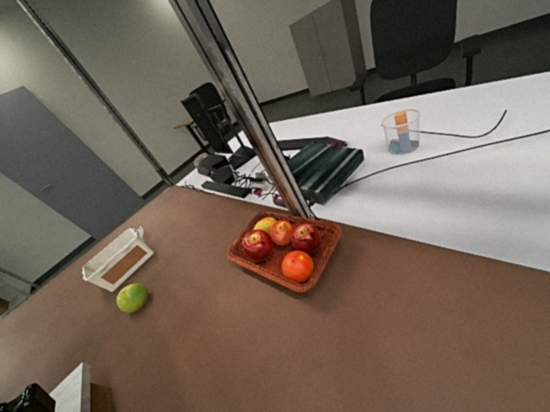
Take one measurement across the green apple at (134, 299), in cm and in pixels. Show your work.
Actual size ≈ 8.2 cm
Opposite edges: (123, 288), (141, 306)
Size in the image = √((141 - 123)² + (306 - 288)²) = 25 px
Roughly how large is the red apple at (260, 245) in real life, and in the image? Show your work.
Actual size ≈ 8.3 cm
Opposite edges: (241, 245), (273, 245)
Size in the image = 273 - 241 = 32 px
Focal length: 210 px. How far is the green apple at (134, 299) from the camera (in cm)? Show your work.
Distance from the camera = focal length · actual size / size in the image = 210 · 8.2 / 25 = 68.9 cm
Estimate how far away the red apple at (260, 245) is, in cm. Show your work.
Distance from the camera = focal length · actual size / size in the image = 210 · 8.3 / 32 = 54.5 cm
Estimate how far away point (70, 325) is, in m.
0.784
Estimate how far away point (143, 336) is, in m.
0.595
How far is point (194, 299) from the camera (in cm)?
61.5
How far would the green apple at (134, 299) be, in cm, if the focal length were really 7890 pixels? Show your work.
Distance from the camera = focal length · actual size / size in the image = 7890 · 8.2 / 25 = 2587.9 cm
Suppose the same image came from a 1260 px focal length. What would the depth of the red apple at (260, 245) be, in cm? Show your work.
Distance from the camera = focal length · actual size / size in the image = 1260 · 8.3 / 32 = 326.8 cm
